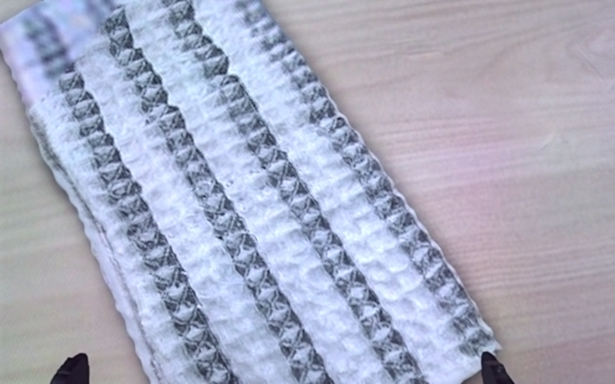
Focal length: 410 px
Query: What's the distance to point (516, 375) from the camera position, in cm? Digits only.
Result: 18.3
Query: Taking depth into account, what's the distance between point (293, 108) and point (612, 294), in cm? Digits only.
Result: 17.8
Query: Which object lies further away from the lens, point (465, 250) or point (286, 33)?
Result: point (286, 33)
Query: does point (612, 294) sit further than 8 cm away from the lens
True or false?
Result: True
